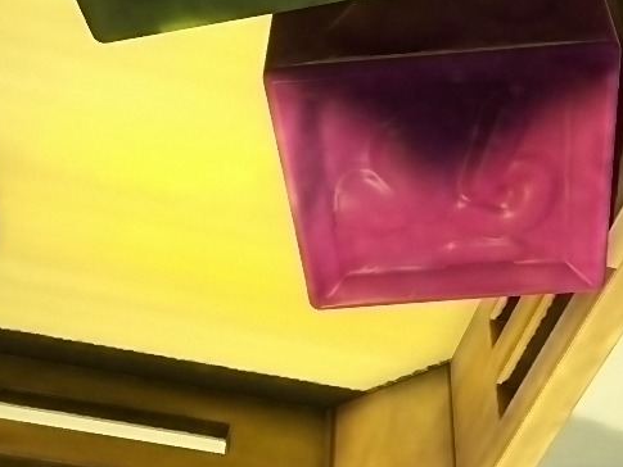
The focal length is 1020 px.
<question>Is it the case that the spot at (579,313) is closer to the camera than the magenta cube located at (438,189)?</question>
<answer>No</answer>
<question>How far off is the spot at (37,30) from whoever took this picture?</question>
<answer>21.4 cm</answer>
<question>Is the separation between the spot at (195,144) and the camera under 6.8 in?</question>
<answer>No</answer>
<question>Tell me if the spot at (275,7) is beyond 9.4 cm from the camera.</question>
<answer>Yes</answer>
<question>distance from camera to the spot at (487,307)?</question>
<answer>25.6 cm</answer>
